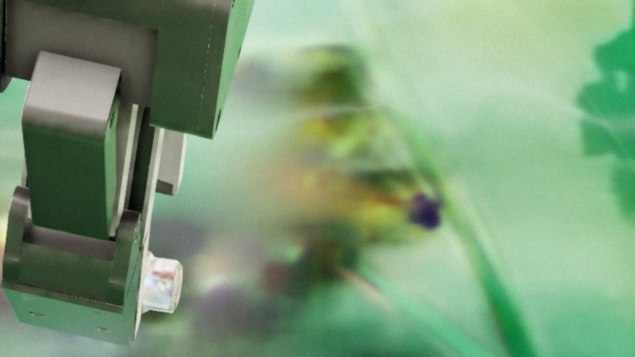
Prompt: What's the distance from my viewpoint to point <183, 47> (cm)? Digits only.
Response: 39.6

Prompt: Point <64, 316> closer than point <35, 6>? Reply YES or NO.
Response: NO

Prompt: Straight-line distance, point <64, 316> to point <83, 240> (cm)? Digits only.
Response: 2.5

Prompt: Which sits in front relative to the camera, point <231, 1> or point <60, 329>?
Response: point <231, 1>

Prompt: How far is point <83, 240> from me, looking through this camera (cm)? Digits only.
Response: 45.9

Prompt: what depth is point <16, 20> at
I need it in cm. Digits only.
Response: 40.2

